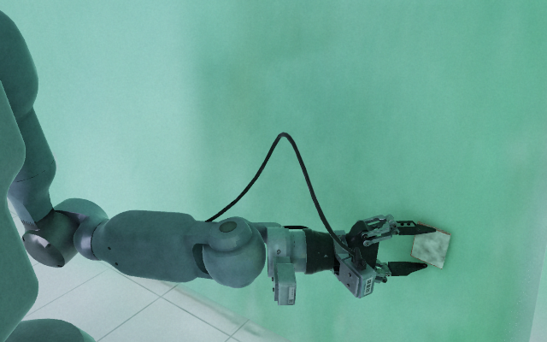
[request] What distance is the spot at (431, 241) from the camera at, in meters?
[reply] The distance from the camera to the spot at (431, 241) comes out to 0.59 meters.
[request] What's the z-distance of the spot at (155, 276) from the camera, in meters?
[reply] Seen from the camera, the spot at (155, 276) lies at a depth of 0.62 meters.
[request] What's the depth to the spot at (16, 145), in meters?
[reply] The z-distance from the camera to the spot at (16, 145) is 0.44 meters.
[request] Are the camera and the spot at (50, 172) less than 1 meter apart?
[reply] yes
